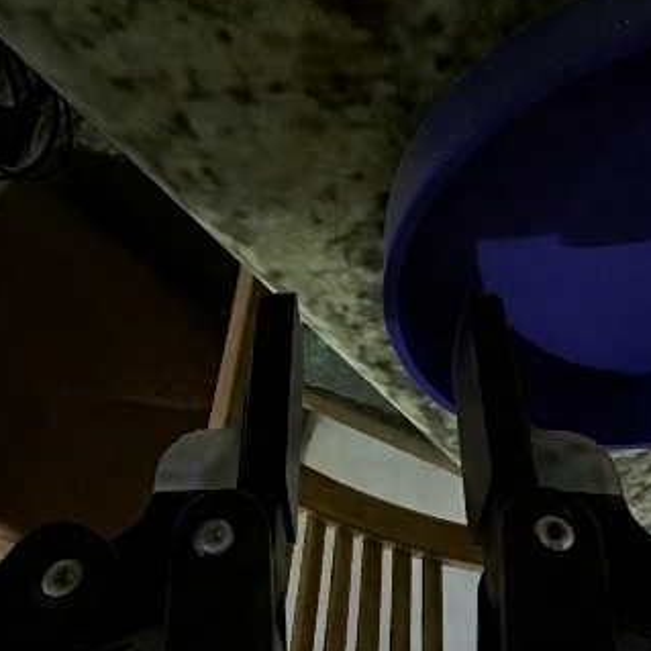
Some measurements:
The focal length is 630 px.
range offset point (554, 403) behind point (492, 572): 3.2 in
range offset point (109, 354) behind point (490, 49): 41.9 in
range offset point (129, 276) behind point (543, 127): 45.7 in
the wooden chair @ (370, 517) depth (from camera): 32.4 in
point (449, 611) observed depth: 39.9 in
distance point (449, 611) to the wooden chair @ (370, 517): 12.0 in
